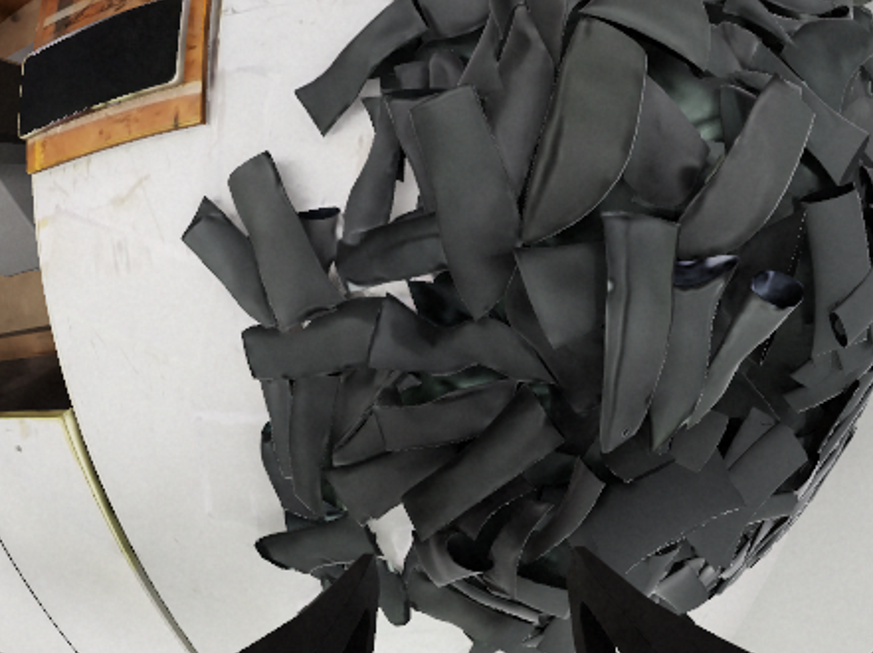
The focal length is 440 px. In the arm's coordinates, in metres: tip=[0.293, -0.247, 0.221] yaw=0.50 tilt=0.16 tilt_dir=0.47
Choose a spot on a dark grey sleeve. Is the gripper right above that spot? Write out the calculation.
Dark grey sleeve: pixel (351, 68)
Where the gripper would land: (421, 356)
Offset right in the image: about -0.041 m
Offset up in the image: about 0.182 m
Image right, in the arm's axes = (cos(yaw), sin(yaw)) = (cos(0.50), sin(0.50)) = (0.878, 0.479)
Image up, in the arm's axes = (-sin(yaw), cos(yaw)) = (-0.479, 0.878)
Move = offset right * image right + offset up * image up = -0.041 * (0.878, 0.479) + 0.182 * (-0.479, 0.878) = (-0.123, 0.140) m
New position = tip + move = (0.293, -0.247) + (-0.123, 0.140) = (0.170, -0.107) m
Distance to move = sqrt((-0.123)^2 + 0.140^2) = 0.186 m
Lined up (within 0.02 m)? 0.186 >= 0.02, so no
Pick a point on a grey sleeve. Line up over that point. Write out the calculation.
Grey sleeve: pixel (628, 369)
Where the gripper would land: (421, 356)
Offset right in the image: about 0.085 m
Offset up in the image: about 0.022 m (measured in the arm's xy plane; from this camera angle, the point appears below the landing spot)
Image right, in the arm's axes = (cos(yaw), sin(yaw)) = (cos(0.50), sin(0.50)) = (0.878, 0.479)
Image up, in the arm's axes = (-sin(yaw), cos(yaw)) = (-0.479, 0.878)
Move = offset right * image right + offset up * image up = 0.085 * (0.878, 0.479) + 0.022 * (-0.479, 0.878) = (0.064, 0.060) m
New position = tip + move = (0.293, -0.247) + (0.064, 0.060) = (0.357, -0.187) m
Distance to move = sqrt(0.064^2 + 0.060^2) = 0.088 m
Lined up already (within 0.02 m)? 0.088 >= 0.02, so no
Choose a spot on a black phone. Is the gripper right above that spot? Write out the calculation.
Black phone: pixel (52, 72)
Where the gripper would land: (421, 356)
Offset right in the image: about -0.286 m
Offset up in the image: about 0.231 m
Image right, in the arm's axes = (cos(yaw), sin(yaw)) = (cos(0.50), sin(0.50)) = (0.878, 0.479)
Image up, in the arm's axes = (-sin(yaw), cos(yaw)) = (-0.479, 0.878)
Move = offset right * image right + offset up * image up = -0.286 * (0.878, 0.479) + 0.231 * (-0.479, 0.878) = (-0.362, 0.066) m
New position = tip + move = (0.293, -0.247) + (-0.362, 0.066) = (-0.069, -0.181) m
Distance to move = sqrt((-0.362)^2 + 0.066^2) = 0.368 m
Lined up (within 0.02 m)? 0.368 >= 0.02, so no
